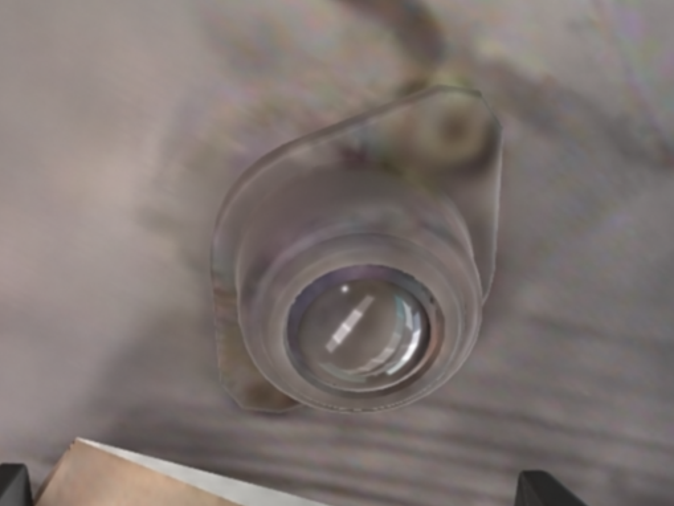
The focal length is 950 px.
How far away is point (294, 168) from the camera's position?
0.326 feet

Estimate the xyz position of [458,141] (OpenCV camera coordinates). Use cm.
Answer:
(1.3, -1.2, 9.9)

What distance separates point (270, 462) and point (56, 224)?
0.04 meters

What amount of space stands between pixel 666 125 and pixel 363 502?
0.199 feet

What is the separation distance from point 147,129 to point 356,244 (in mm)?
26

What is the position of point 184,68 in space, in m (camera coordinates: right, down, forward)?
(-0.016, -0.019, 0.096)

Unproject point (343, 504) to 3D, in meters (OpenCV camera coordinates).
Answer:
(0.001, 0.033, 0.126)

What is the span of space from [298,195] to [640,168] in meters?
0.04

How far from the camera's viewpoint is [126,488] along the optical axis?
0.336 feet

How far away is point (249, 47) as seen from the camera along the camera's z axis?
0.312ft

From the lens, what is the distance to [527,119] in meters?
0.10

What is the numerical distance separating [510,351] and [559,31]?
3.9 cm

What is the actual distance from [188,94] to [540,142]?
0.124 feet

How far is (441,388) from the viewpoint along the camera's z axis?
11.8 centimetres

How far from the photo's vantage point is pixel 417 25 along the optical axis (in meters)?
0.10

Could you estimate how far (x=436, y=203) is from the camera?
9.9 cm

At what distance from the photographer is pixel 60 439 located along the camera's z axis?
0.12m

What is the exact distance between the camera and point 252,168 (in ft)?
0.33
